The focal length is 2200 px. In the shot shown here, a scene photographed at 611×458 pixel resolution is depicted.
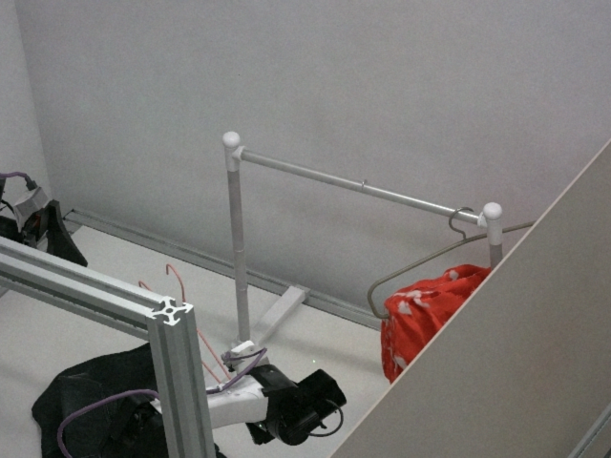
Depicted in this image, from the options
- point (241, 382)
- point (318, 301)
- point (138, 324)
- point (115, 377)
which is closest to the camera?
point (138, 324)

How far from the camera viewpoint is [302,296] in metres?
4.095

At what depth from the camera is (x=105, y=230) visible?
4365 millimetres

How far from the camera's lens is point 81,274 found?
2.518 m

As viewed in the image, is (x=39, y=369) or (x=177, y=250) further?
(x=177, y=250)

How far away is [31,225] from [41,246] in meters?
0.701

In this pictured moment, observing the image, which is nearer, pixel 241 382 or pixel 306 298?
pixel 241 382

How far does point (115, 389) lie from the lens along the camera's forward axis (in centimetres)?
386.4

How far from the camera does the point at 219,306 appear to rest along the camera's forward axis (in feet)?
13.506

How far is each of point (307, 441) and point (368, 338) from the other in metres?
0.288

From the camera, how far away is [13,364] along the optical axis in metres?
4.035

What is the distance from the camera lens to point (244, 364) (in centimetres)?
341.5

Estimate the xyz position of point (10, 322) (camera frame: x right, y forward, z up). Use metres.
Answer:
(-0.555, 4.133, -0.175)

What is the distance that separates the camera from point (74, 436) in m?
3.750

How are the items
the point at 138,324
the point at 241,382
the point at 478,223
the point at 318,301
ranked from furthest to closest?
the point at 318,301 → the point at 478,223 → the point at 241,382 → the point at 138,324

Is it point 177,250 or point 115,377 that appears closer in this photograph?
point 115,377

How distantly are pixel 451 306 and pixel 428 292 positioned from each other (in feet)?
0.148

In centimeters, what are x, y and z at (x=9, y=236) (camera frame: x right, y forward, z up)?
(-49.3, 365.2, -1.2)

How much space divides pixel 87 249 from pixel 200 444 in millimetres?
1760

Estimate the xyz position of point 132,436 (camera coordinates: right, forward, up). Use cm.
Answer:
(-25.6, 324.1, -30.6)

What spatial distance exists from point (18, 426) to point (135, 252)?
1.690ft

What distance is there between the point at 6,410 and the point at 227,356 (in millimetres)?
701

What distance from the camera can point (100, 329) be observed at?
4092 millimetres
